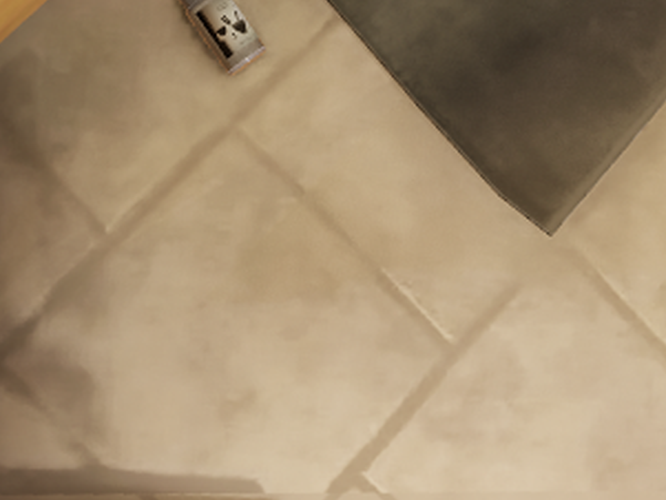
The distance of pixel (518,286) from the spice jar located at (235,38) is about 37.0cm.
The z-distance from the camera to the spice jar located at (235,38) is 95.8cm.
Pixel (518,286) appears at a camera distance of 107.1cm.
